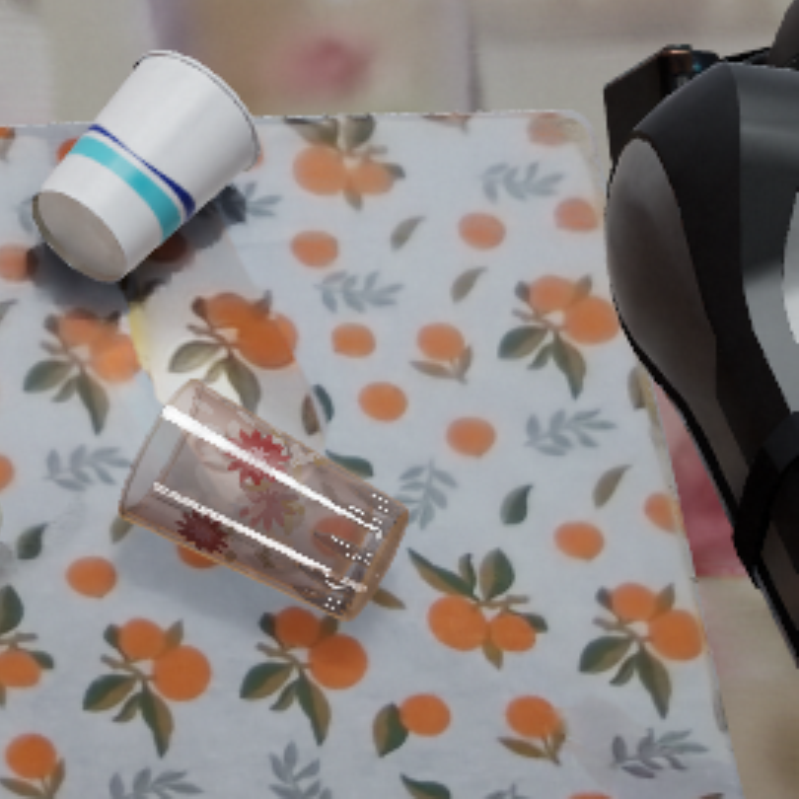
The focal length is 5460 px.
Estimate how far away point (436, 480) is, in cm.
231.0
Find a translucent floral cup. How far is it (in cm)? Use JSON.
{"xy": [208, 457], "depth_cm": 223.9}
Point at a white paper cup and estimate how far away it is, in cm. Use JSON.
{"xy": [196, 128], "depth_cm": 235.4}
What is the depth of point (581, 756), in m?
2.224
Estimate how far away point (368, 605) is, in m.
2.268
